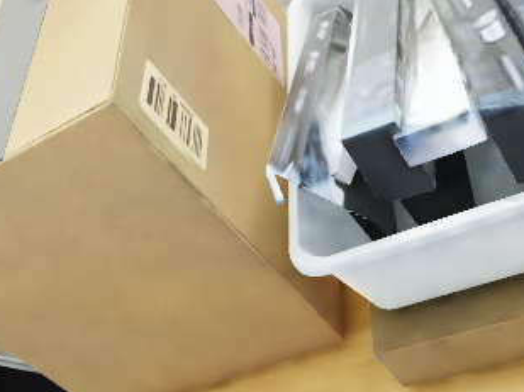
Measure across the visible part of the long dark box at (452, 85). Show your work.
Real size ≈ 7.9 cm
Edge pixels: (402, 111), (523, 50)
Apparent size = sqrt((523 - 402)^2 + (111 - 50)^2) = 136 px
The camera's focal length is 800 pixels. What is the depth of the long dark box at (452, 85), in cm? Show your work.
Depth = focal length * real size / apparent size = 800 * 7.9 / 136 = 46.5 cm
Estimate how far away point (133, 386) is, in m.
0.726
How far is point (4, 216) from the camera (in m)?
0.571
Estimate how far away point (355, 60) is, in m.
0.574
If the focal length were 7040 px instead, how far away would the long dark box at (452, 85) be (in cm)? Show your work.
Depth = focal length * real size / apparent size = 7040 * 7.9 / 136 = 408.9 cm
